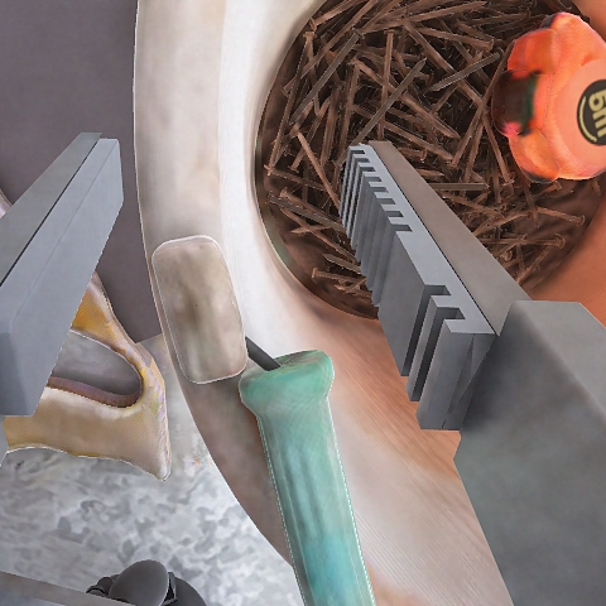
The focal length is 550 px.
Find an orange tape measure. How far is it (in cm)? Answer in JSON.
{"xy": [542, 115], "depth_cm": 24.9}
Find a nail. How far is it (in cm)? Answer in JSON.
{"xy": [393, 99], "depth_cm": 25.5}
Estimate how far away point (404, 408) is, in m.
0.240
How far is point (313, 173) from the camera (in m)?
0.272
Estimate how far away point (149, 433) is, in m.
0.312
